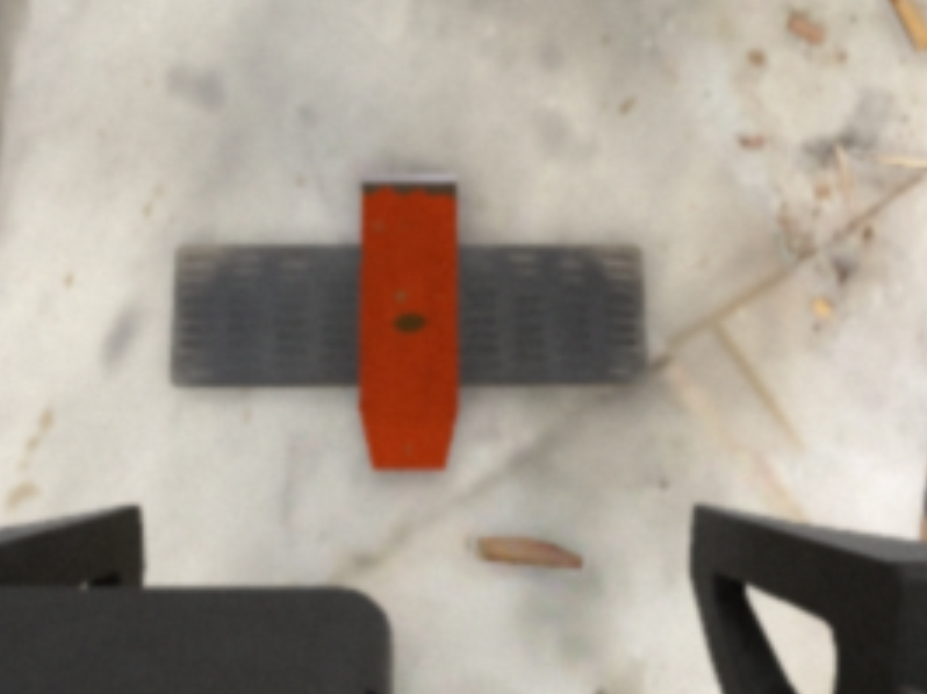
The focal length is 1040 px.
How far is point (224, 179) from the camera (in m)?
0.381
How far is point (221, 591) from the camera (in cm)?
11.0
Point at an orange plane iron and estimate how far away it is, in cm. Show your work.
Pixel: (416, 360)
Edge pixels: (409, 175), (409, 470)
Size in pixels = 470 - 175 = 295 px
Actual size: about 10.3 cm
Depth = focal length * actual size / size in pixels = 1040 * 10.3 / 295 = 36.3 cm
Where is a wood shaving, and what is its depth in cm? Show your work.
Pixel: (514, 552)
Edge pixels: (477, 547), (581, 556)
Size in pixels = sqrt((581 - 477)^2 + (556 - 547)^2) = 104 px
Actual size: about 3.5 cm
Depth = focal length * actual size / size in pixels = 1040 * 3.5 / 104 = 35.0 cm
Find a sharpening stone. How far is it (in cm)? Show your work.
Pixel: (576, 329)
Edge pixels: (457, 315), (644, 315)
Size in pixels = 644 - 457 = 187 px
Actual size: about 6.6 cm
Depth = focal length * actual size / size in pixels = 1040 * 6.6 / 187 = 36.7 cm
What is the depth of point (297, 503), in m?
0.358
